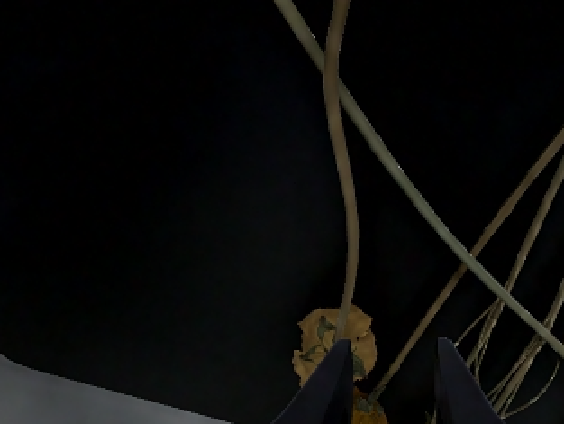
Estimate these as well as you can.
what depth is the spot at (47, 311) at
~11.7 in.
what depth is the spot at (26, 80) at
~8.6 in.
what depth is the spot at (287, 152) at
~8.2 in.
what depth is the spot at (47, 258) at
~10.8 in.
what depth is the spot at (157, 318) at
~11.1 in.
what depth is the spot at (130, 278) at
~10.6 in.
